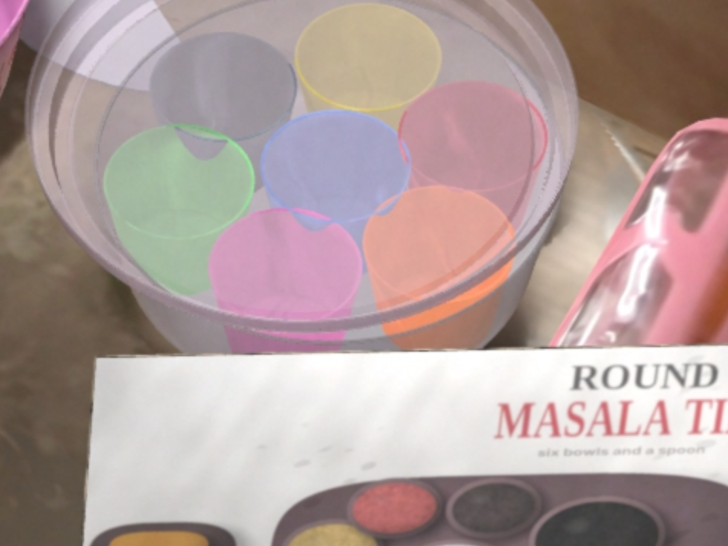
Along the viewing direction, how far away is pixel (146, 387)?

About 176 cm.

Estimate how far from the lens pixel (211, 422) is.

About 173 cm.

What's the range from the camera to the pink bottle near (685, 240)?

About 182 cm.

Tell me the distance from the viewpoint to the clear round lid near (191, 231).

About 185 cm.

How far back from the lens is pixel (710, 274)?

About 181 cm.

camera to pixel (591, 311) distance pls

About 180 cm.

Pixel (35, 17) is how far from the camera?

About 201 cm.

